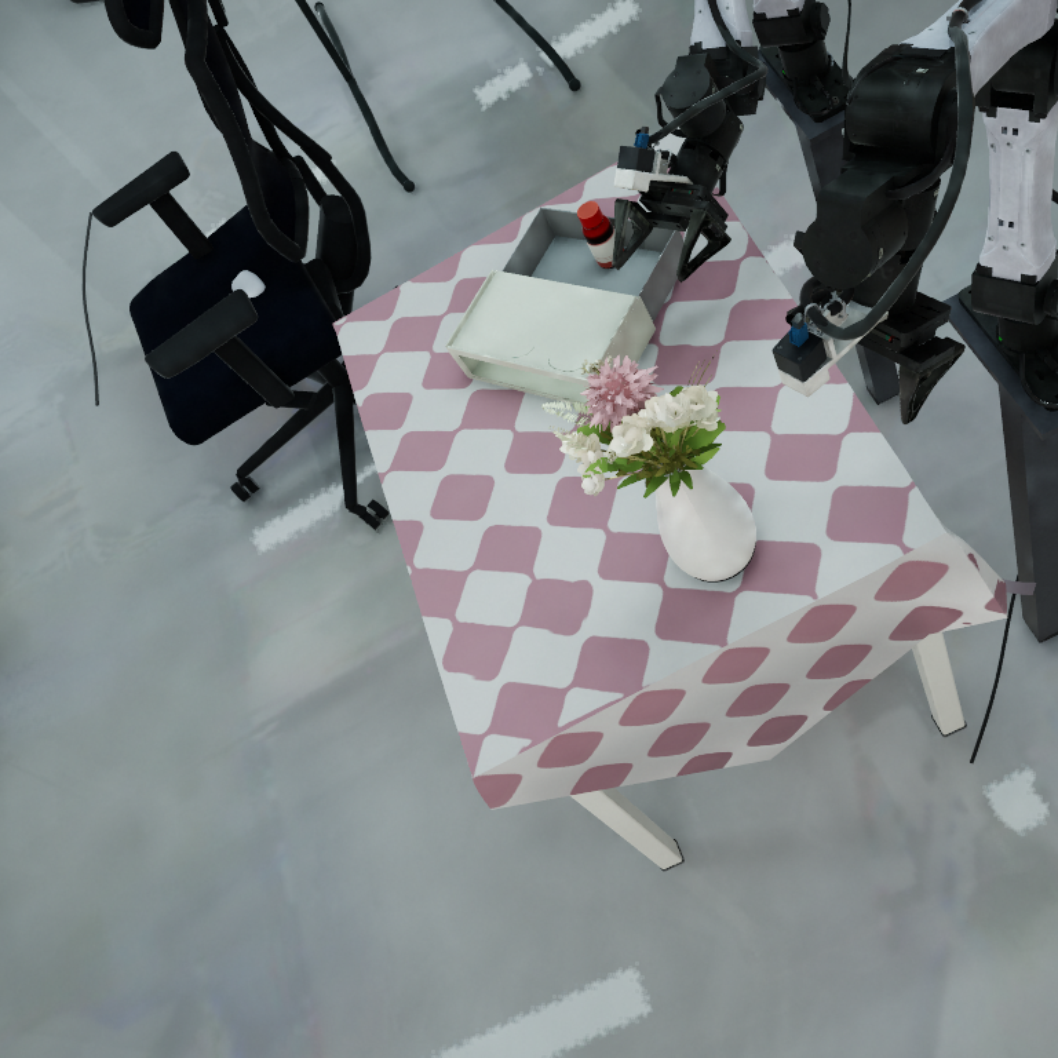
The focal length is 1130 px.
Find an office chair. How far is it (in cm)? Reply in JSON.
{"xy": [186, 338], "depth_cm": 208.1}
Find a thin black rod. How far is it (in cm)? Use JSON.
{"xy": [405, 179], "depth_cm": 313.3}
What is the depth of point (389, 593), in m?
2.495
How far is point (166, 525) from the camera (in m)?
2.880
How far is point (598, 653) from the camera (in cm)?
132.6
